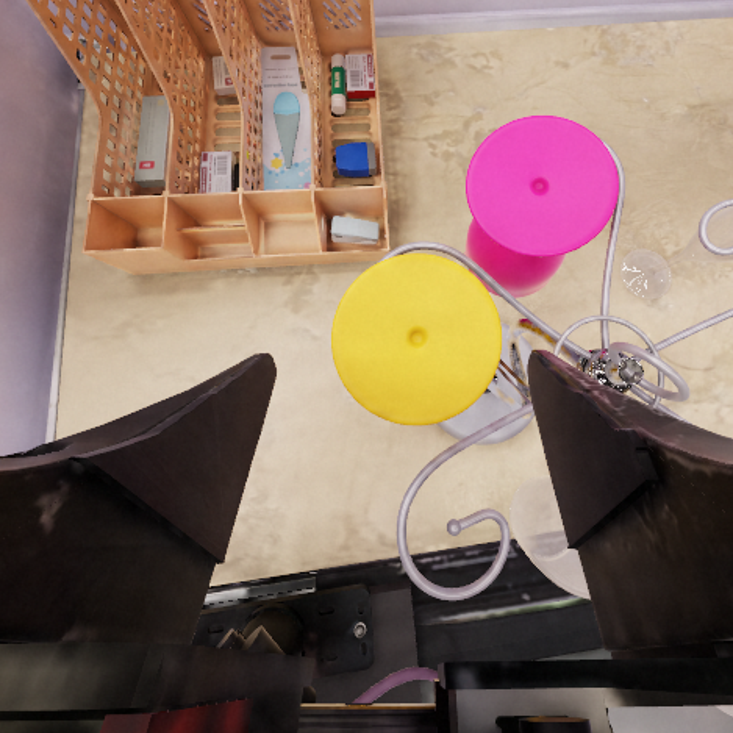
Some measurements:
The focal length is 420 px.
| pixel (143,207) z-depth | 49.0 cm. |
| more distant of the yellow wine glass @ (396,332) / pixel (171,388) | Pixel (171,388). |
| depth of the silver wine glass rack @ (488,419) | 49.9 cm. |
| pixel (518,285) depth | 29.6 cm. |
